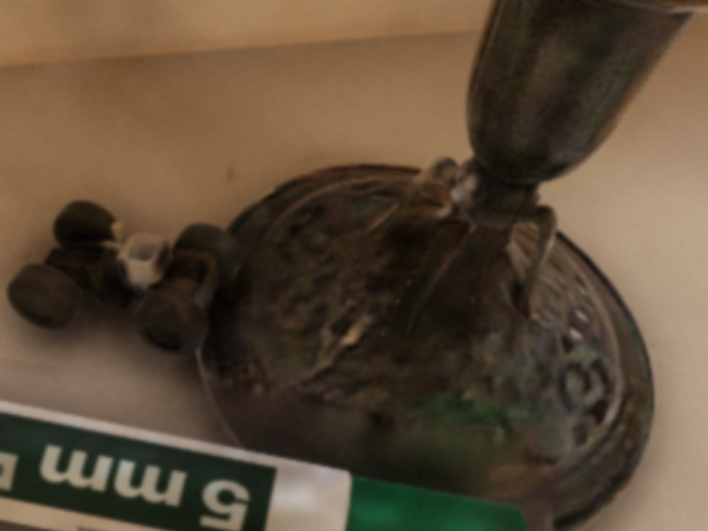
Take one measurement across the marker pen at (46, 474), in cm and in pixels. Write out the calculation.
Physical span ≈ 1.7 cm
Edge pixels: (36, 526), (59, 412)
Span in pixels = √((59 - 36)² + (526 - 412)²) = 116 px
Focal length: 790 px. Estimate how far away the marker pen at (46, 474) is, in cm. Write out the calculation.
Depth = focal length × physical span / span in pixels = 790 × 1.7 / 116 = 11.6 cm
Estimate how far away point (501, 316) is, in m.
0.139
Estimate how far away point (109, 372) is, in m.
0.149
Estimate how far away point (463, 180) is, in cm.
12.7
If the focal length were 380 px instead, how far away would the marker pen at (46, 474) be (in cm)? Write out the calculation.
Depth = focal length × physical span / span in pixels = 380 × 1.7 / 116 = 5.6 cm
